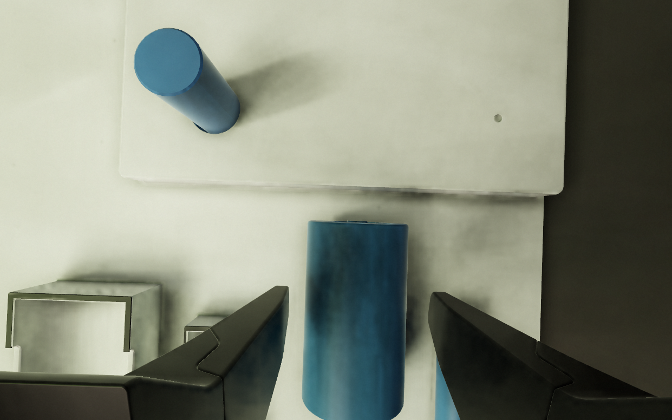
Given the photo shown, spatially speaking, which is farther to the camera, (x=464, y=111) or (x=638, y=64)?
(x=638, y=64)

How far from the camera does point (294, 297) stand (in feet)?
0.426

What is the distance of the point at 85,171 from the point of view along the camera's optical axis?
0.129 meters

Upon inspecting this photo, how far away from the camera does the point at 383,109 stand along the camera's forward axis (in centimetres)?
11.8

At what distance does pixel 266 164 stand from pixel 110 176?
6.3 cm

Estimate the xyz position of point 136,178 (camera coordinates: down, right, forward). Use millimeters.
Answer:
(-11, -68, 117)

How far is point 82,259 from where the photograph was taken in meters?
0.128

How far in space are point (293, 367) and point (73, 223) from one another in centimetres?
9.8

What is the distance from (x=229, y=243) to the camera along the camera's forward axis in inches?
5.10

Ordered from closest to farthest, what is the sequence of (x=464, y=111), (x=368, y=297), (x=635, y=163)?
(x=368, y=297) → (x=464, y=111) → (x=635, y=163)

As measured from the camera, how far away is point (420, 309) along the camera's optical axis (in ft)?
0.430

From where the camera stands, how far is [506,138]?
11.9 cm

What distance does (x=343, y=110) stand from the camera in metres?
0.118

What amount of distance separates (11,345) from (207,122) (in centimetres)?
9.3

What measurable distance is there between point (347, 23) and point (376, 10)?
11 millimetres

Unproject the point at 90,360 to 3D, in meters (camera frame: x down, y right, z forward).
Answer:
(0.055, -0.090, 0.126)
